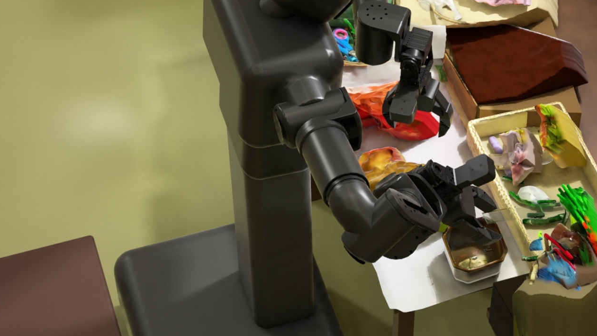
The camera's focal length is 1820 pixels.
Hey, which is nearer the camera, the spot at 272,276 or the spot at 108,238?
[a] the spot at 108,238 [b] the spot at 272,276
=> [b]
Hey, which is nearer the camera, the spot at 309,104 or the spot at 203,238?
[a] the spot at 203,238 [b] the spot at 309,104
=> [b]
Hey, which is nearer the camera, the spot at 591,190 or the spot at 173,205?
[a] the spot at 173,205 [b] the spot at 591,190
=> [b]
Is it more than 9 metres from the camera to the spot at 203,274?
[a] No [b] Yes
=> [a]
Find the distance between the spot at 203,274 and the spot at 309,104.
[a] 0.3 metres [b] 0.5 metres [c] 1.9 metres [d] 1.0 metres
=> [d]
